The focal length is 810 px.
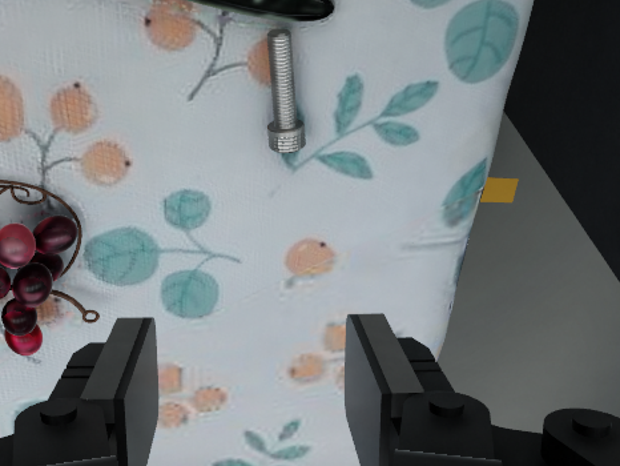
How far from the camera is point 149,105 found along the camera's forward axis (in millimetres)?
337

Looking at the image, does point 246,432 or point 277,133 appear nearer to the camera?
point 277,133

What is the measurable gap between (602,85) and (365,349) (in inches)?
15.90

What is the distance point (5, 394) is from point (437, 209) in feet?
0.792

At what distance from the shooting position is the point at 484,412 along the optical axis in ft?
0.375

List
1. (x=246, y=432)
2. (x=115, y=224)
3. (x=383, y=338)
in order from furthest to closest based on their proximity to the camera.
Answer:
1. (x=246, y=432)
2. (x=115, y=224)
3. (x=383, y=338)

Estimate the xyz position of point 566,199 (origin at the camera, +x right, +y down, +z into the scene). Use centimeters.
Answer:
(16.4, -2.2, 52.9)

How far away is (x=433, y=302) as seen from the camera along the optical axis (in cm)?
41.2

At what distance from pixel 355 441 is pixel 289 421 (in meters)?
0.311

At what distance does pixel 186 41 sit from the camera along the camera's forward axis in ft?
1.060

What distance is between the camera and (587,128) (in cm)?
50.6

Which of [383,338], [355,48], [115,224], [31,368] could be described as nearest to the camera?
[383,338]

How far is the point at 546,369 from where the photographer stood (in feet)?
4.589

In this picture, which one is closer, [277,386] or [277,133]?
[277,133]

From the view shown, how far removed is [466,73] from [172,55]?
0.122 m

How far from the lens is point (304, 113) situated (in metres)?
0.346

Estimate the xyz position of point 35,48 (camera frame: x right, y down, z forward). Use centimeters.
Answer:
(-10.9, -7.3, 31.8)

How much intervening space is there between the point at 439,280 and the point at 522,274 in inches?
35.95

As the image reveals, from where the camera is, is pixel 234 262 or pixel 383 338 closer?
pixel 383 338

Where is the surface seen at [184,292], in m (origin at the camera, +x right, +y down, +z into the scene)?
(-0.062, 0.029, 0.393)

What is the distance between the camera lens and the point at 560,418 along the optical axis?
113mm

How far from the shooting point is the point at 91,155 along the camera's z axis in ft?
1.137
